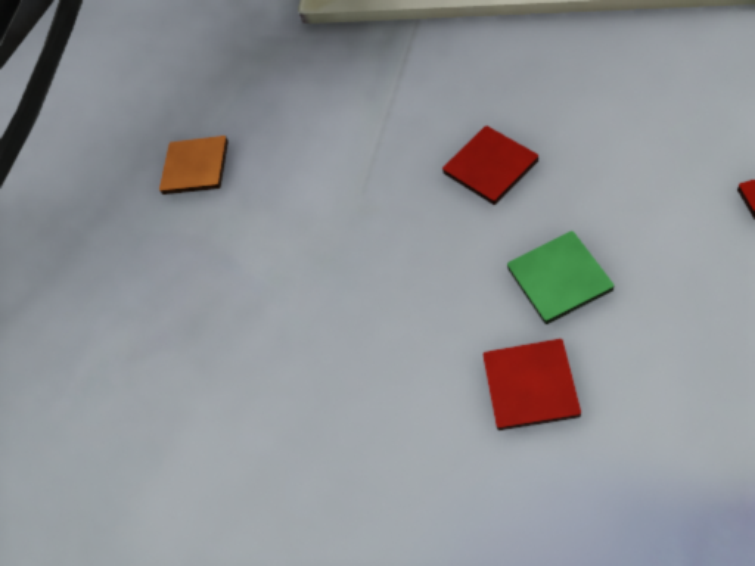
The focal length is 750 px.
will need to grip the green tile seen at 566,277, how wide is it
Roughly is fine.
1 inch

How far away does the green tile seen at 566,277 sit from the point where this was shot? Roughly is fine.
9 inches

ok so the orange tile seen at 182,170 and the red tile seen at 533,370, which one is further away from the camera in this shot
The orange tile

